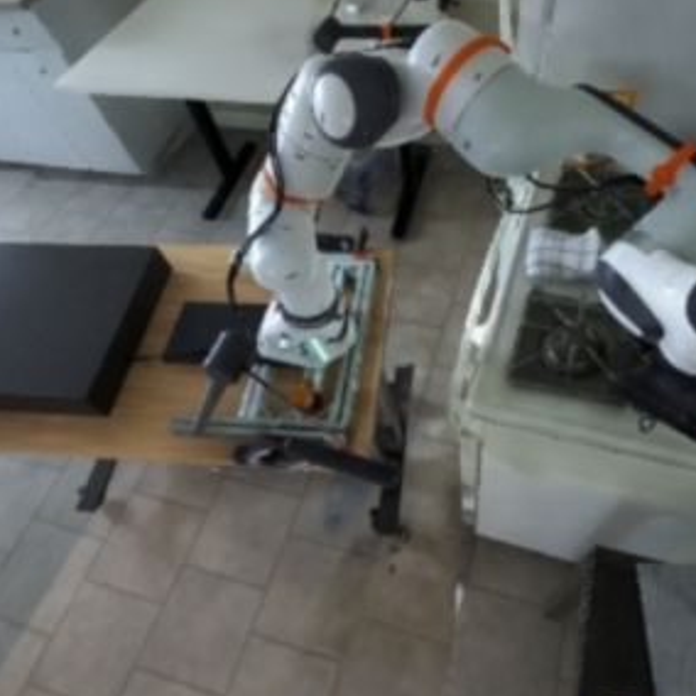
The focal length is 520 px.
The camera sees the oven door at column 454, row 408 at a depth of 104.6 centimetres.
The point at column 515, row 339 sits 95.6 centimetres from the camera.
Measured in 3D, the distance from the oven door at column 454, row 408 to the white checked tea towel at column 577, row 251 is 40.0 centimetres.
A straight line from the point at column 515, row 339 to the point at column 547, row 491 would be 37.8 centimetres long.
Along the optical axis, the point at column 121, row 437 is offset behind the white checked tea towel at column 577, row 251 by 23.9 centimetres.
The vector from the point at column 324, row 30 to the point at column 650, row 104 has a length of 72.4 centimetres.
